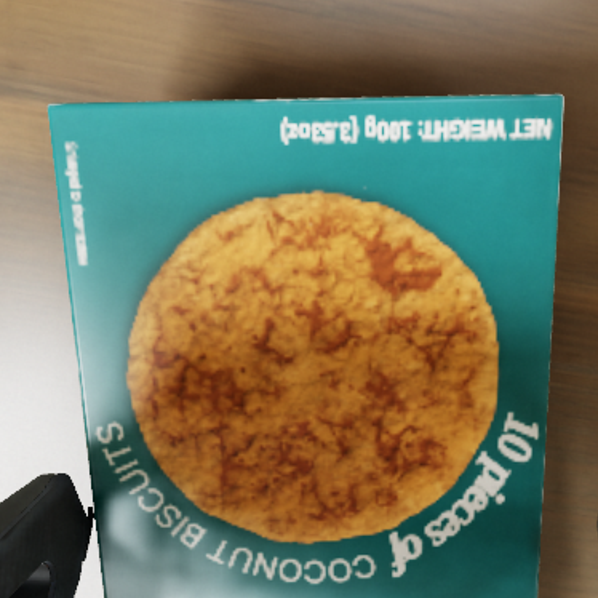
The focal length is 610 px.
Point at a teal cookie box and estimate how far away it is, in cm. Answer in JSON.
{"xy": [352, 496], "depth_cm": 10.2}
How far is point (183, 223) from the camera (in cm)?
9.2
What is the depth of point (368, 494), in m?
0.102
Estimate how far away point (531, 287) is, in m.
0.095
